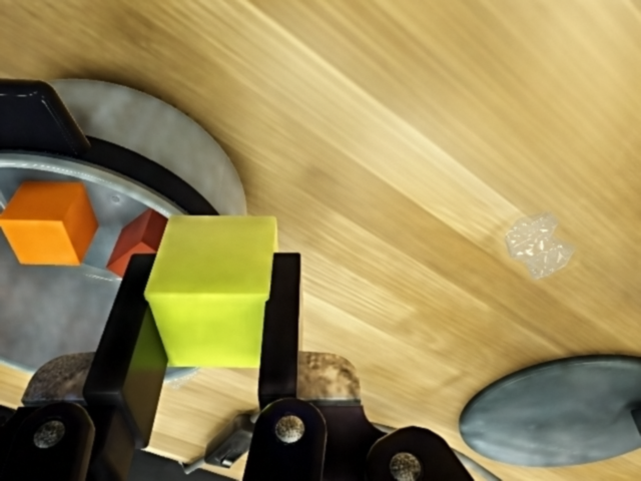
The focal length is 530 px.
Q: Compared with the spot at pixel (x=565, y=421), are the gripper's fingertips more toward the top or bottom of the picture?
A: top
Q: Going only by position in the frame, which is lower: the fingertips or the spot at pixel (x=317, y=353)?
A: the spot at pixel (x=317, y=353)
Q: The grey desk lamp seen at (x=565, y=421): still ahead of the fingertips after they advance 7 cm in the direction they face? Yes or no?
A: yes
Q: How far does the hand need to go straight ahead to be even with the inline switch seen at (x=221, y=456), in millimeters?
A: 87 mm
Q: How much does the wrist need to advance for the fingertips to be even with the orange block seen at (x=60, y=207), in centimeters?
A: 8.3 cm
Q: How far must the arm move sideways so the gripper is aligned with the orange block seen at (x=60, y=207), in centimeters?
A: 8.3 cm to the left
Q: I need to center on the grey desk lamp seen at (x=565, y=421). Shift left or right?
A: right
